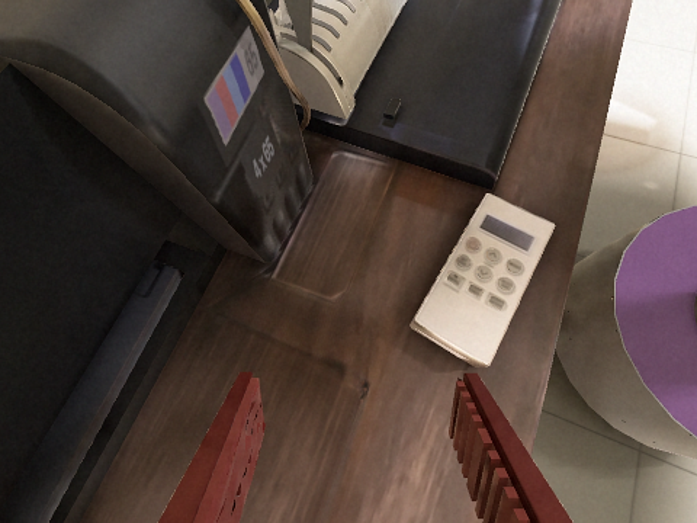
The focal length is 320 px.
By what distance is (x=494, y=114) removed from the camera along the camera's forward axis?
25.3 cm

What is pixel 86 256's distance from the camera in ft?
0.47

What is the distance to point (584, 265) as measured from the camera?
2.910 feet

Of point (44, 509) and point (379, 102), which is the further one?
point (379, 102)

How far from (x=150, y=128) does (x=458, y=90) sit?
0.24 m

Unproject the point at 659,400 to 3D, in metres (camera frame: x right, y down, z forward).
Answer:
(0.596, 0.265, 0.622)

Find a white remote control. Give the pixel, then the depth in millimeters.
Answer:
[491,254], 217 millimeters

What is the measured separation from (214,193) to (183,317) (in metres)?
0.12

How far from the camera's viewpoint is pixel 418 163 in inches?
10.30

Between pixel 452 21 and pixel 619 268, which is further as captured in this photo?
pixel 619 268

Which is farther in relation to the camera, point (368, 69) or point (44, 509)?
point (368, 69)

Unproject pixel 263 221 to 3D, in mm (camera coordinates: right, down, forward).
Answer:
(-54, -25, 204)

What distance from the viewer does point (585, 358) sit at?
0.78m

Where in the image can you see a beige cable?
[298, 95]

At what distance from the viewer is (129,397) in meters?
0.21

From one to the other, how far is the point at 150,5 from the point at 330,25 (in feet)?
0.55

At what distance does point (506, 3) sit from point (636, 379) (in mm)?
727

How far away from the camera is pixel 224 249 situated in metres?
0.25

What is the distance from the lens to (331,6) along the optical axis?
0.24 m
